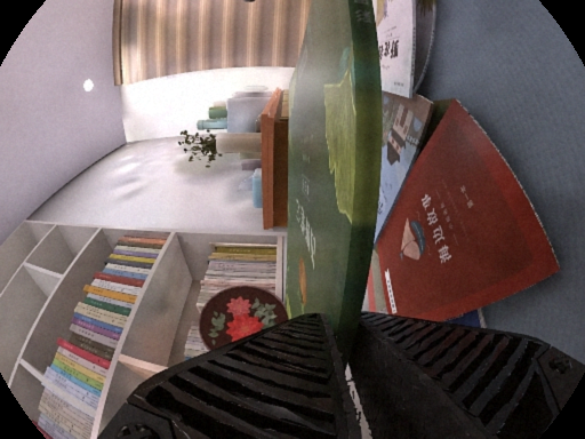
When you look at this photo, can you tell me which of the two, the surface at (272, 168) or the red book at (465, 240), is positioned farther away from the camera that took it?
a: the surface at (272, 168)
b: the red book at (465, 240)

a

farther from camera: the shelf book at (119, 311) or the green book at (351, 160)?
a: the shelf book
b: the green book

a

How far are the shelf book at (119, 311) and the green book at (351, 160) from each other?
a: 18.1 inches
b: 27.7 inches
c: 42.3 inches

b

